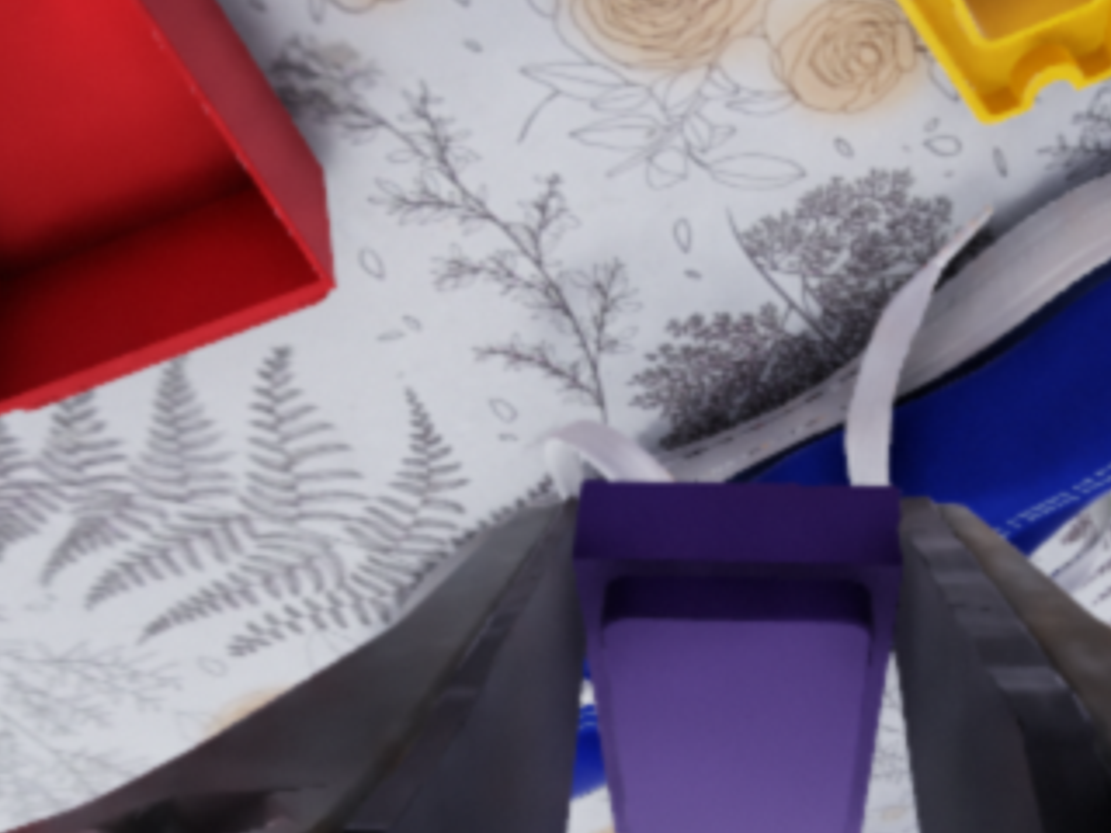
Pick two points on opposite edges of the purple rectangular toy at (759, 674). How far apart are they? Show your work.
Physical size ≈ 3.1 cm
Endpoints: (590, 671), (885, 677)
Size in pixels = √((885 - 590)² + (677 - 671)²) = 295 px
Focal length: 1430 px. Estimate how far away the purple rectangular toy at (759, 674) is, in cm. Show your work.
Depth = focal length × physical size / size in pixels = 1430 × 3.1 / 295 = 15.0 cm
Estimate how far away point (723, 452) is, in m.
0.332
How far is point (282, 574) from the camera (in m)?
0.341
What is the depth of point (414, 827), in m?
0.080
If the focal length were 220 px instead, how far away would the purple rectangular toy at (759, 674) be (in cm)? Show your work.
Depth = focal length × physical size / size in pixels = 220 × 3.1 / 295 = 2.3 cm
